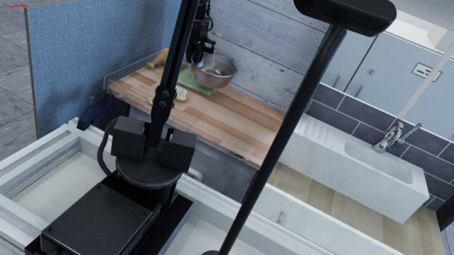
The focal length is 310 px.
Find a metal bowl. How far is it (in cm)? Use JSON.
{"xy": [212, 69], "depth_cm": 80.8}
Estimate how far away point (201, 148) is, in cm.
69.5
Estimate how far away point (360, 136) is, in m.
0.788
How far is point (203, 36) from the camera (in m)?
0.739
